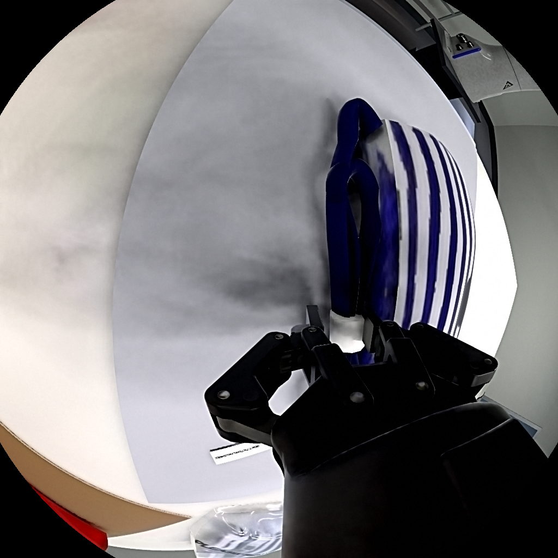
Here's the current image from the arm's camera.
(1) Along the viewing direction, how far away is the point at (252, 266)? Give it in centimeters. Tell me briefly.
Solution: 14.3 centimetres or so.
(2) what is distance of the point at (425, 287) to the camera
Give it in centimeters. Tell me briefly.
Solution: Around 13.6 centimetres.
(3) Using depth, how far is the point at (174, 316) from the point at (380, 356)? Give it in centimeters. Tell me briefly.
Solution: Around 13.0 centimetres, point to point.
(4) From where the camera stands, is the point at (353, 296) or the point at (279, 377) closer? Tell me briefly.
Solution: The point at (279, 377) is nearer.
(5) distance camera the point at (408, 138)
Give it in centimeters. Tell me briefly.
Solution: 11.3 centimetres, roughly.
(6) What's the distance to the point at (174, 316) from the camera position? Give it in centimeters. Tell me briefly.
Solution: About 12.9 centimetres from the camera.
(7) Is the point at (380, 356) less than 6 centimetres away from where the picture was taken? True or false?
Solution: false
